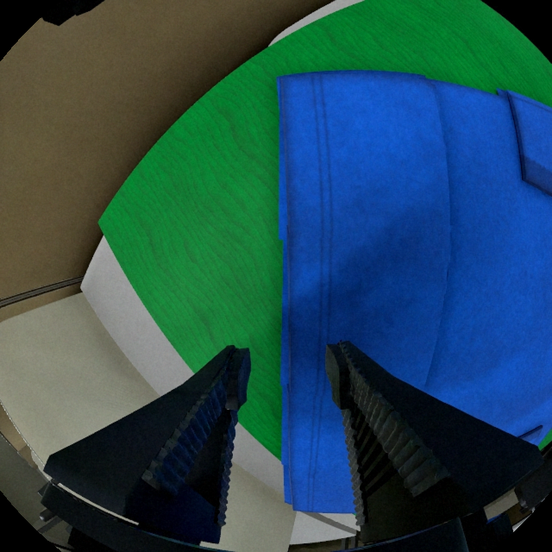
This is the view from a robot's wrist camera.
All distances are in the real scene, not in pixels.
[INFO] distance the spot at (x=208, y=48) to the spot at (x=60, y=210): 244mm
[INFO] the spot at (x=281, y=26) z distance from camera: 183mm
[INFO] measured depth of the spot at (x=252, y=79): 100mm
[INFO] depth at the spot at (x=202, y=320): 134mm
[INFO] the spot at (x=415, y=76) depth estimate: 78mm
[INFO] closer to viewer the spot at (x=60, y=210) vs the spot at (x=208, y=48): The spot at (x=208, y=48)
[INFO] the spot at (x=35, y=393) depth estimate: 157mm
